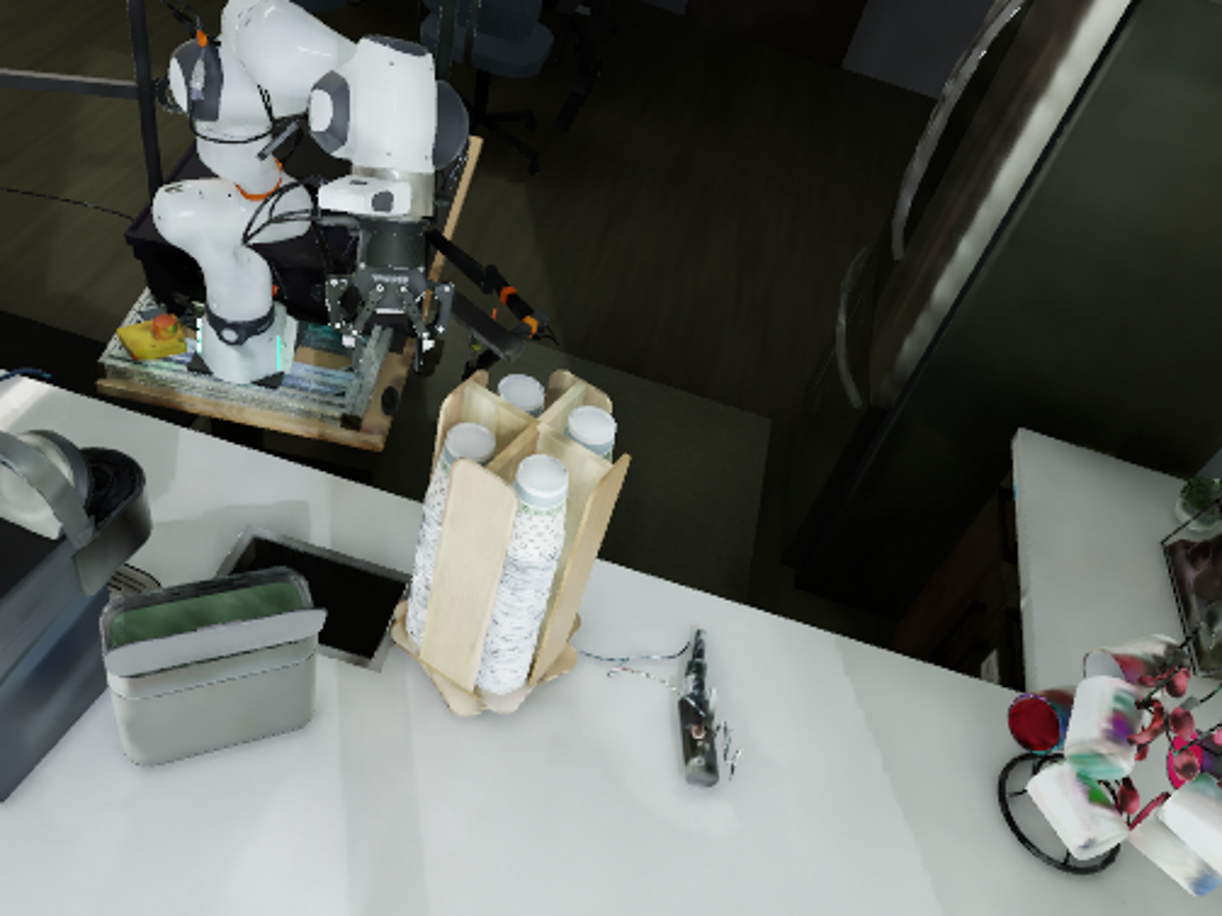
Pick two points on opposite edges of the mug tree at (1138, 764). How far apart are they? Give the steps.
Real size ≈ 31.4 cm
Endpoints: (1109, 646), (1165, 871)
Size in pixels = √((1165 − 1109)² + (871 − 646)²) = 232 px
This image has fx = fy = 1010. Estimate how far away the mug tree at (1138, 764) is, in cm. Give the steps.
Depth = focal length × real size / size in pixels = 1010 × 31.4 / 232 = 136.7 cm
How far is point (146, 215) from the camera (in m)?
1.92
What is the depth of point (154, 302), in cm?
199.9
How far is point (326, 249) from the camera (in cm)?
192.9
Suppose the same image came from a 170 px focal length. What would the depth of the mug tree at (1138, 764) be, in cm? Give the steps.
Depth = focal length × real size / size in pixels = 170 × 31.4 / 232 = 23.0 cm
